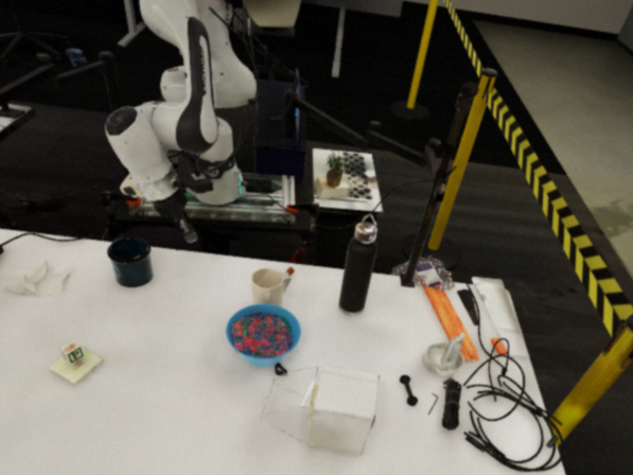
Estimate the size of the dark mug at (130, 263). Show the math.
True size ≈ 13.2 cm
Edge pixels: (127, 237), (133, 287)
Size in the image = √((133 − 127)² + (287 − 237)²) = 50 px
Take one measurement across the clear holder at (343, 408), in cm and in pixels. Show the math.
True size ≈ 17.4 cm
Edge pixels: (312, 445), (327, 364)
Size in the image = √((327 − 312)² + (445 − 364)²) = 82 px
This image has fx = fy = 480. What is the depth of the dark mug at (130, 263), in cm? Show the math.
Distance from the camera = focal length × true size / size in the image = 480 × 13.2 / 50 = 126.7 cm
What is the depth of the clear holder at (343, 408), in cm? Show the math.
Distance from the camera = focal length × true size / size in the image = 480 × 17.4 / 82 = 101.9 cm
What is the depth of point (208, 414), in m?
1.052
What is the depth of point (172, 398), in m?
1.068
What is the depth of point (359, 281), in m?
1.224
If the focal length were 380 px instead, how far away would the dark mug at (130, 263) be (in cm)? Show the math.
Distance from the camera = focal length × true size / size in the image = 380 × 13.2 / 50 = 100.3 cm
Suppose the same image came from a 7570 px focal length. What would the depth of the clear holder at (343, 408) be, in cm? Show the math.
Distance from the camera = focal length × true size / size in the image = 7570 × 17.4 / 82 = 1606.3 cm
